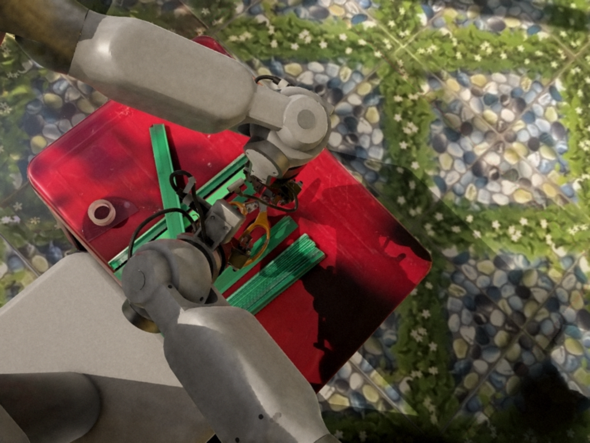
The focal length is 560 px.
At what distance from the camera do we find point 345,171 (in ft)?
3.415

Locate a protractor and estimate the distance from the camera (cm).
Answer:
(123,207), 97.0 cm

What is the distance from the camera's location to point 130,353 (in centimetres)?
113.2

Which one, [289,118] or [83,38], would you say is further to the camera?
[289,118]

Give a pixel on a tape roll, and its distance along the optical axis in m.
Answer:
(95, 206), 0.950 m

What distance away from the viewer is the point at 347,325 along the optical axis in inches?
38.21

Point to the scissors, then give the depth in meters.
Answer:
[256, 205], 0.949 meters

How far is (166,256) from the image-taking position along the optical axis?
0.614 metres

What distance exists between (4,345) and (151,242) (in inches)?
26.16

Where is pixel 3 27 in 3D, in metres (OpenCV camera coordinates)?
(-0.266, -0.177, 0.515)

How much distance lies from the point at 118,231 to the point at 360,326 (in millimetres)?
445

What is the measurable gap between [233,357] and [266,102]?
10.73 inches

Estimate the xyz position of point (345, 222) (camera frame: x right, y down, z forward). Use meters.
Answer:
(0.092, 0.002, 1.016)

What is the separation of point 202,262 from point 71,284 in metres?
0.627

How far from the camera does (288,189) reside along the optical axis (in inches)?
33.11

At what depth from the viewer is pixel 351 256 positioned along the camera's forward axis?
39.44 inches

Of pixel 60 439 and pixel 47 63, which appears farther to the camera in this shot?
pixel 60 439

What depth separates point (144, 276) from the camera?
0.602 meters

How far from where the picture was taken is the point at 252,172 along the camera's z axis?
712 millimetres
